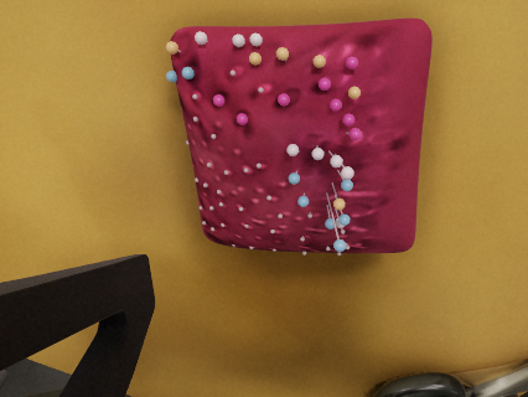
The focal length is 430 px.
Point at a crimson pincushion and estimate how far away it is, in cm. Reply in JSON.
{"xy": [265, 102], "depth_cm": 12.9}
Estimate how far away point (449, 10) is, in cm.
14.7
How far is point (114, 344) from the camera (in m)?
0.086
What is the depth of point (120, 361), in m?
0.086
